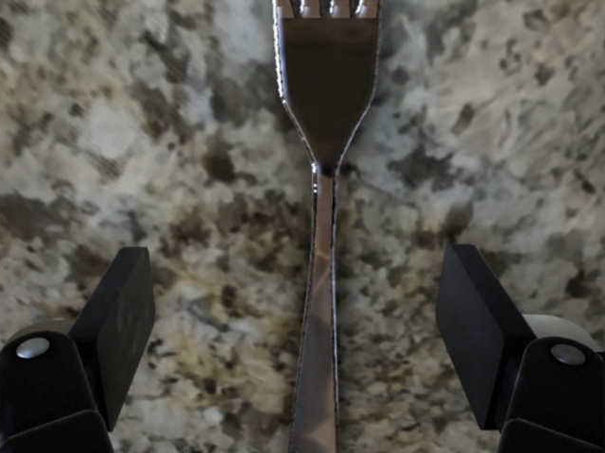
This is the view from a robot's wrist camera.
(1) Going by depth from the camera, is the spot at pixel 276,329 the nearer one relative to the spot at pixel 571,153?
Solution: nope
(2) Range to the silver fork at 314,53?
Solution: roughly 11.6 centimetres
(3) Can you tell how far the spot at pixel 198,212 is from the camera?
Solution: roughly 13.6 centimetres
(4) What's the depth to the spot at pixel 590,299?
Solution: roughly 14.6 centimetres
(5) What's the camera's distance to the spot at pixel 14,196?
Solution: roughly 13.5 centimetres
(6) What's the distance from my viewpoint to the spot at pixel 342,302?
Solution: roughly 14.7 centimetres
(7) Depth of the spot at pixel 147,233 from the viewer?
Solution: roughly 13.9 centimetres
